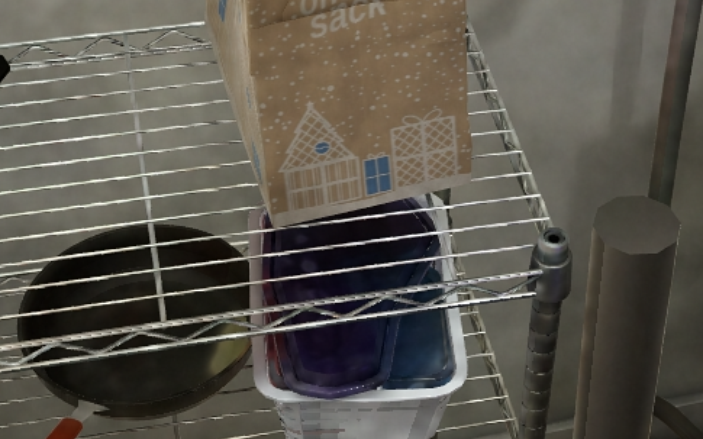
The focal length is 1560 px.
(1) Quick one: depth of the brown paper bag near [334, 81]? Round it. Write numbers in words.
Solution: Four feet.
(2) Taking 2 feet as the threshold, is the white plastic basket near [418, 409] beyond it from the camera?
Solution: Yes.
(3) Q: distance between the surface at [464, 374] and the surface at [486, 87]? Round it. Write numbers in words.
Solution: One foot.
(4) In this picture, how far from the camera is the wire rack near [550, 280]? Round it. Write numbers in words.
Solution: Four feet.
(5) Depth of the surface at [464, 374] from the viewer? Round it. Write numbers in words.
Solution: Five feet.
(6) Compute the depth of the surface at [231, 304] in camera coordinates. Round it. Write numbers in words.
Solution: Five feet.
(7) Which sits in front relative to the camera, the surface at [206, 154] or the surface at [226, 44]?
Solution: The surface at [226, 44].
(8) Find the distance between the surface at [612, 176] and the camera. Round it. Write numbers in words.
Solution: Seven feet.
